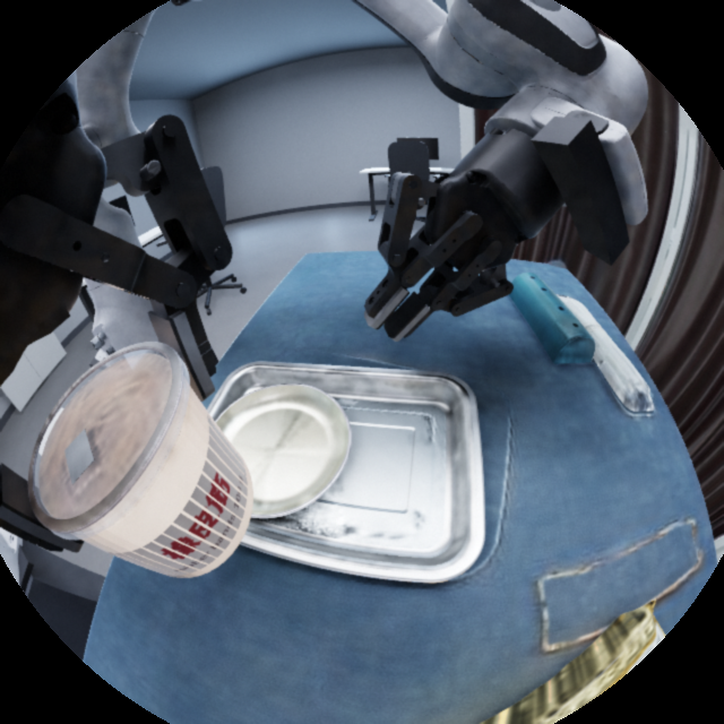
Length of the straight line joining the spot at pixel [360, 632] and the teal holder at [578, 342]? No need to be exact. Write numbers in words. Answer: Thirty-four centimetres.
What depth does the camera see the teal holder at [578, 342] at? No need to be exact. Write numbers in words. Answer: Twenty-six centimetres.
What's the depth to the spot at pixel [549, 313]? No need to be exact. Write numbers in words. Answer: Thirty centimetres.
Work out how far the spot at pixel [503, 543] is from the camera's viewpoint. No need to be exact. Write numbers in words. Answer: Fifteen centimetres.
